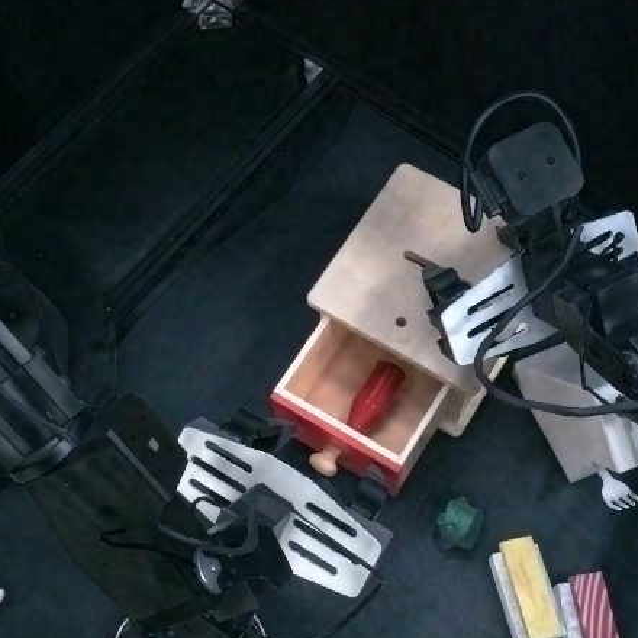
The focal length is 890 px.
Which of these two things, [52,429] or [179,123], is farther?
[179,123]

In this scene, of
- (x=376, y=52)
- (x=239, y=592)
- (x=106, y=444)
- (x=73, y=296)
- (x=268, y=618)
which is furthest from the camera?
(x=376, y=52)

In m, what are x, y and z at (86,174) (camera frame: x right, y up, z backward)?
(-0.226, 0.140, -0.869)

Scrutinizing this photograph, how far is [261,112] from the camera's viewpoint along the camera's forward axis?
0.895 meters

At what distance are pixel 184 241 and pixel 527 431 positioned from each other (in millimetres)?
344

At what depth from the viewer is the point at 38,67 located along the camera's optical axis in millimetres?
814

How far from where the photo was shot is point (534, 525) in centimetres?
71.6

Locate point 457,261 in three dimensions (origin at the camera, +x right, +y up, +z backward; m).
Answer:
(0.107, 0.044, -0.695)

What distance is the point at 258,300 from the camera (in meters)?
0.806

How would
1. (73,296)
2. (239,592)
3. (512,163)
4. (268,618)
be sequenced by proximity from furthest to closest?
(73,296)
(268,618)
(512,163)
(239,592)

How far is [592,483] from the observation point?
73.0 cm

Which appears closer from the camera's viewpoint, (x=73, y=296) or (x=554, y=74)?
(x=554, y=74)

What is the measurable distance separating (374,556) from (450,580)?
18.5 centimetres

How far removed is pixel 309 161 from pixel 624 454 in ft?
1.344

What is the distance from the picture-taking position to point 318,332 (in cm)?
68.4

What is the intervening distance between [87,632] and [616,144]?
1.894 feet

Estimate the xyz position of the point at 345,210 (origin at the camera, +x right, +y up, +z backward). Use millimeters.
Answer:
(25, 101, -843)

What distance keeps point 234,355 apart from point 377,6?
336mm

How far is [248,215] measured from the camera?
33.27 inches

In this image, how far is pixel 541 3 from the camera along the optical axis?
0.681 meters

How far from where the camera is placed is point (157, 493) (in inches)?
15.88

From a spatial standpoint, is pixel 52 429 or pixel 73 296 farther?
pixel 73 296

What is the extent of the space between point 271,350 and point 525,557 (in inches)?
10.79
